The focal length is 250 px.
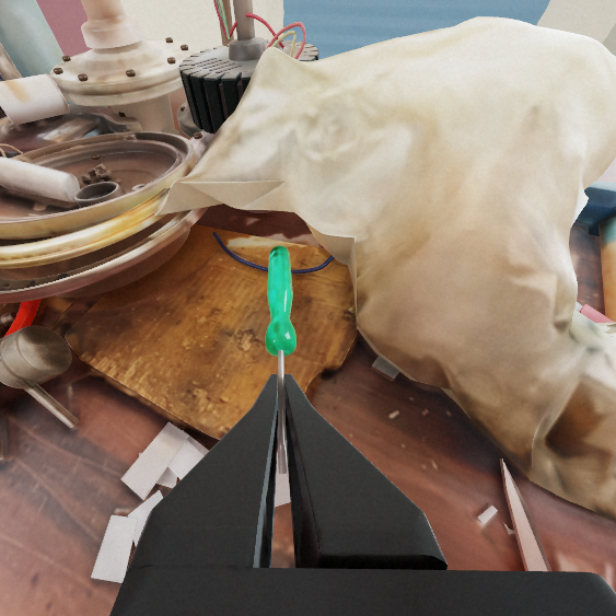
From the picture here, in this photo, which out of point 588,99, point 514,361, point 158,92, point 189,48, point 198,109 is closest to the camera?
point 514,361

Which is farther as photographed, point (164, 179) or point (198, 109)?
point (198, 109)

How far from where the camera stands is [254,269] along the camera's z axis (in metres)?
0.22

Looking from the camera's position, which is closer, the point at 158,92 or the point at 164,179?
the point at 164,179

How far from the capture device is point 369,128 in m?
0.16

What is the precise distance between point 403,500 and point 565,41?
10.32 inches

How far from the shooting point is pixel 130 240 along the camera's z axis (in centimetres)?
22.8

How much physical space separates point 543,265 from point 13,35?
633 millimetres

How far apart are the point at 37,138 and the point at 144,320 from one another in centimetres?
23.8

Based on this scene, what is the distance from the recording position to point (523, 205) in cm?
15.7

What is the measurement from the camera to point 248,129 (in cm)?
15.5

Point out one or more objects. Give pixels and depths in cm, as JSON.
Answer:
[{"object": "fan motor housing", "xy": [41, 263], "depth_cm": 12.6}, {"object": "green handled screwdriver", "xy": [285, 346], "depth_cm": 11.8}, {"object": "gear puller", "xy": [10, 365], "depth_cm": 11.5}, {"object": "white fan motor", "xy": [130, 79], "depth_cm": 25.3}]

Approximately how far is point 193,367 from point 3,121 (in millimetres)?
366

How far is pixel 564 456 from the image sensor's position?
0.549ft

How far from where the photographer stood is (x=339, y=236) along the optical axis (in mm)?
194

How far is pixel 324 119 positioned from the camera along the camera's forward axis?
15.9 cm

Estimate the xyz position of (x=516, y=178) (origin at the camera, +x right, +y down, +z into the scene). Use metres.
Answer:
(0.106, -0.066, 0.158)

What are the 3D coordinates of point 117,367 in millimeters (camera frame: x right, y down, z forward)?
(-140, 44, 157)
